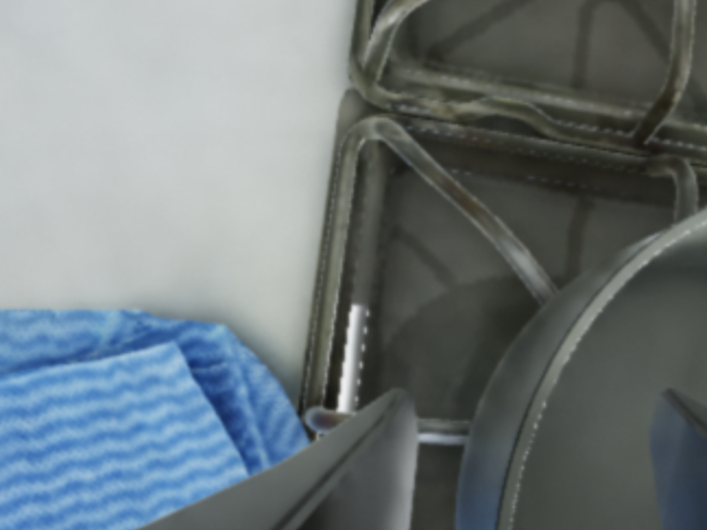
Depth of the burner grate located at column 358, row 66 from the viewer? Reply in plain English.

The burner grate located at column 358, row 66 lies at roughly 28.2 cm from the camera.

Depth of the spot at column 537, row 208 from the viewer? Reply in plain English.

The spot at column 537, row 208 lies at roughly 31.0 cm from the camera.

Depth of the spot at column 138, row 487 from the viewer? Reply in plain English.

The spot at column 138, row 487 lies at roughly 26.6 cm from the camera.

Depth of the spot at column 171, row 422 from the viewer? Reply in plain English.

The spot at column 171, row 422 lies at roughly 26.1 cm from the camera.

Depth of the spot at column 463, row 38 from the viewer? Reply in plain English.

The spot at column 463, row 38 lies at roughly 31.3 cm from the camera.

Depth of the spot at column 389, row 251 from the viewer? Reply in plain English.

The spot at column 389, row 251 lies at roughly 30.3 cm from the camera.

